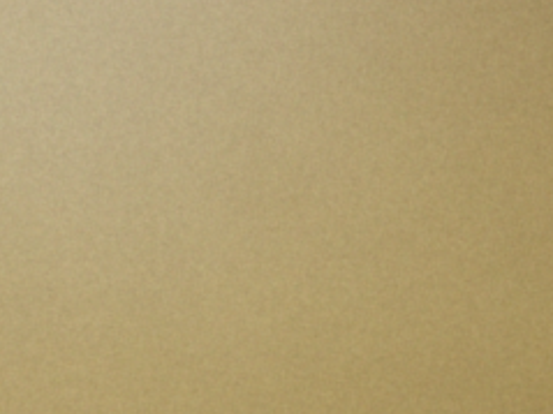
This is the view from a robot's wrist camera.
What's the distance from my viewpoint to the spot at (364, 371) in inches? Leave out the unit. 5.4
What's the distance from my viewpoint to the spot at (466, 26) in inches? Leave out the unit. 5.3
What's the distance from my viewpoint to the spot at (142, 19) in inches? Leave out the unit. 5.3
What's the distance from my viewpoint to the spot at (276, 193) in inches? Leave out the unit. 5.3
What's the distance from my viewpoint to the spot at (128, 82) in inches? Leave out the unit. 5.3
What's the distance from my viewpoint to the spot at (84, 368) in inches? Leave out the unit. 5.4
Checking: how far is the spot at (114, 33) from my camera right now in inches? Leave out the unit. 5.3
